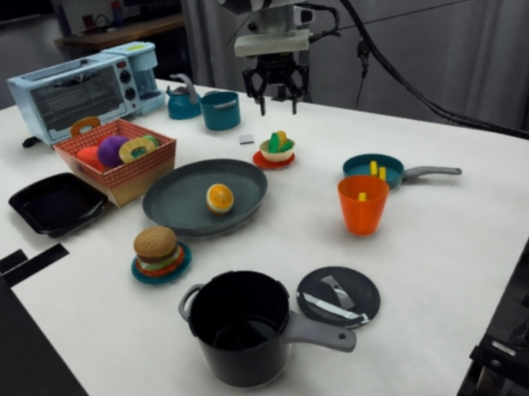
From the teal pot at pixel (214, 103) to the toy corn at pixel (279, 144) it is 36.8 cm.
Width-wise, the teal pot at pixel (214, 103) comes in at 10.7 cm.
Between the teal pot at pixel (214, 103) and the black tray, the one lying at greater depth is the teal pot.
